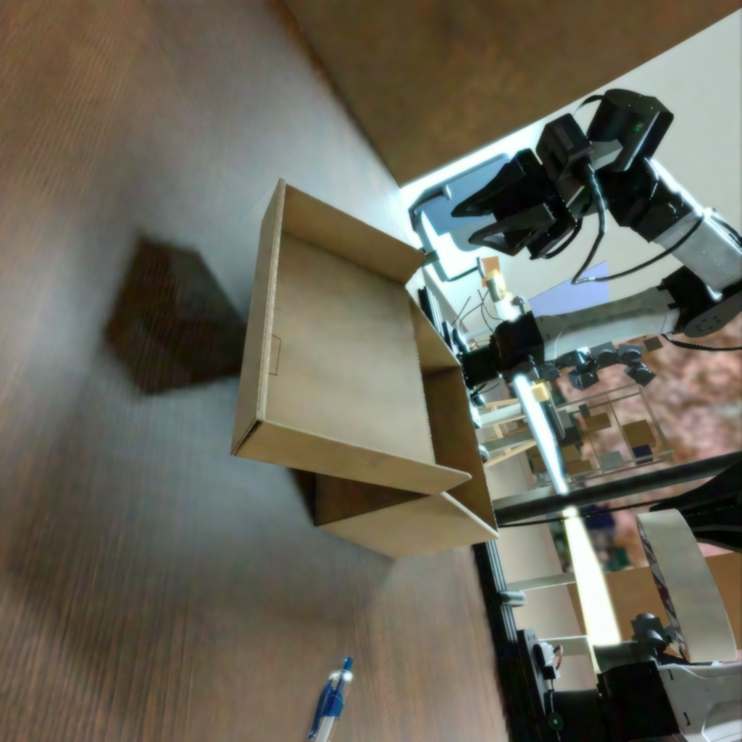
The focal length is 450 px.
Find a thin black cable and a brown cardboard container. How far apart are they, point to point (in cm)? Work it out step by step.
Thin black cable: pixel (656, 501), depth: about 59.9 cm
Brown cardboard container: pixel (371, 402), depth: about 30.0 cm
Difference across the image: about 41.1 cm
Depth difference = 59.9 - 30.0 = 29.9 cm
Total distance = sqrt(difference across the image^2 + depth difference^2) = sqrt(41.1^2 + 29.9^2) = 50.8 cm
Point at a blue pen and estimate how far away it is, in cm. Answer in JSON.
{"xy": [327, 711], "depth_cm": 26.4}
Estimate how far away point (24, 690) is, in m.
0.153
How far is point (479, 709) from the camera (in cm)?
46.9
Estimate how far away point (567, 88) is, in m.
0.919
